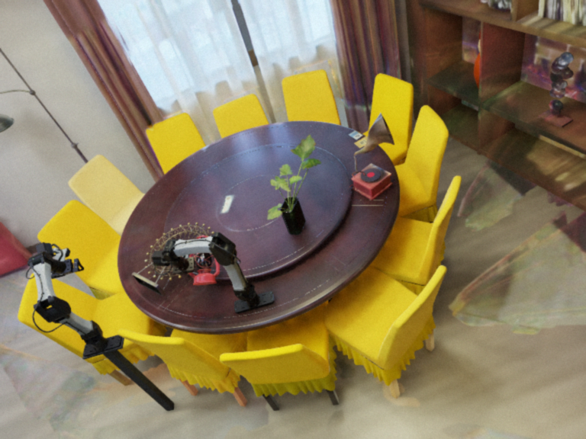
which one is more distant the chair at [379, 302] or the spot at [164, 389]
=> The spot at [164, 389]
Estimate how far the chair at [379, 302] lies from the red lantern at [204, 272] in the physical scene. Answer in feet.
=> 3.0 feet
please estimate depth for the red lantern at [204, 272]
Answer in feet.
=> 7.0 feet
